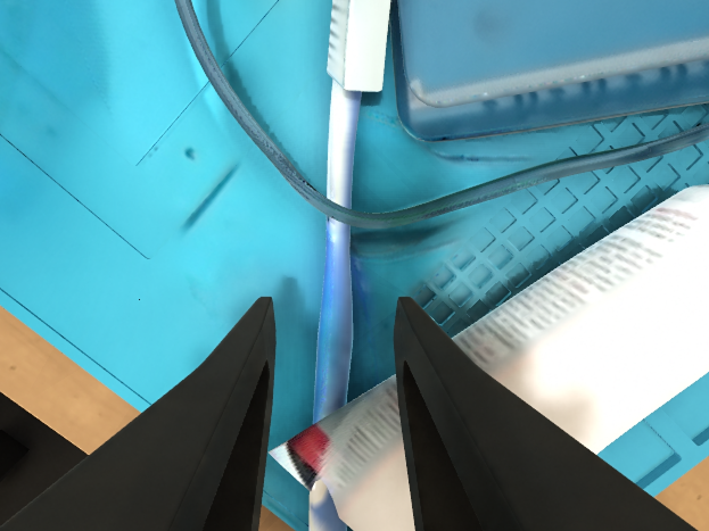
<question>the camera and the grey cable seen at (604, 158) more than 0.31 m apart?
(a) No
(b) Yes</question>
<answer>a</answer>
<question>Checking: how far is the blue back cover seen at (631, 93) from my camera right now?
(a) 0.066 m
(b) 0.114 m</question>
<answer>b</answer>
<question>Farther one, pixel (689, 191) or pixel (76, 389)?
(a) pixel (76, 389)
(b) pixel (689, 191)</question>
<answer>a</answer>
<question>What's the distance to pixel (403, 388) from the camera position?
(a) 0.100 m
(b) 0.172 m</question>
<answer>a</answer>
